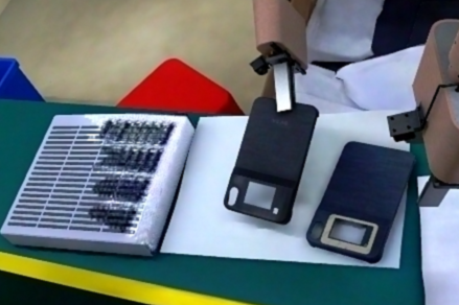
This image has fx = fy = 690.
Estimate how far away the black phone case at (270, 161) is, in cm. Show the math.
True size ≈ 18.2 cm
Edge pixels: (255, 217), (284, 111)
Size in the image = sqrt((284 - 255)^2 + (217 - 111)^2) = 110 px
Depth = focal length * true size / size in the image = 690 * 18.2 / 110 = 114.2 cm
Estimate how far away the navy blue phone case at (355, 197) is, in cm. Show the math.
True size ≈ 12.1 cm
Edge pixels: (327, 187), (397, 212)
Size in the image = sqrt((397 - 327)^2 + (212 - 187)^2) = 74 px
Depth = focal length * true size / size in the image = 690 * 12.1 / 74 = 112.8 cm
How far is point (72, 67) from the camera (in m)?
2.823
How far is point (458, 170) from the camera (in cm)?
70.7
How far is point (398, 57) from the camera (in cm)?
138.5
